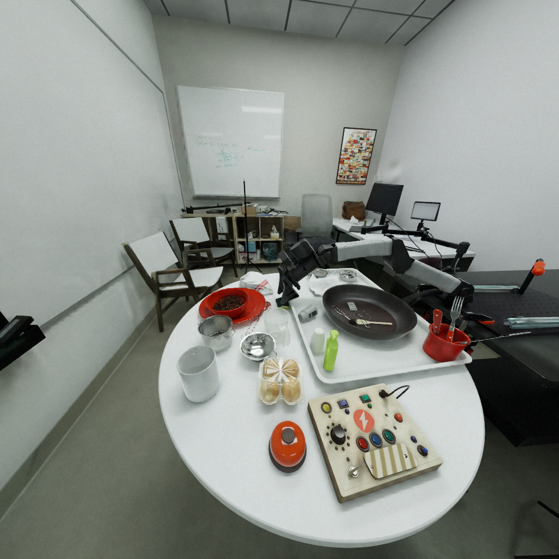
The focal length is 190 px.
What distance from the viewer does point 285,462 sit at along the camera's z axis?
31.4 cm

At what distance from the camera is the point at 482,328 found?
60.3cm

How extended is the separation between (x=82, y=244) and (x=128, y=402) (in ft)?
3.152

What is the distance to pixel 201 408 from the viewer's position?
0.413 metres

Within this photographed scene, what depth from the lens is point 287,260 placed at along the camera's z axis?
25.60 inches

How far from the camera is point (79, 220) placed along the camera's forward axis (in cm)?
105.5

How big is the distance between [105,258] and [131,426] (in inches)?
40.17

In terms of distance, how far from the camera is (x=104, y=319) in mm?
1225

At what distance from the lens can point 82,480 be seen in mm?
814

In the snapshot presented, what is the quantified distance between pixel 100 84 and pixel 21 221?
1128mm

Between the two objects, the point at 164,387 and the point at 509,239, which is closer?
the point at 164,387

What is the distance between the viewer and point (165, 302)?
6.644 ft

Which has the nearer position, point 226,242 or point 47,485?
point 47,485

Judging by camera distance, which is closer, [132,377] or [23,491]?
[23,491]

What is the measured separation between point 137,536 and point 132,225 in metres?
1.747

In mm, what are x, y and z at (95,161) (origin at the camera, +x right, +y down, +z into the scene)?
(-1161, -747, 1177)

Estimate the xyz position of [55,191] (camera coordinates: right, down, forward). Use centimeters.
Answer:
(-112.1, -43.8, 93.2)
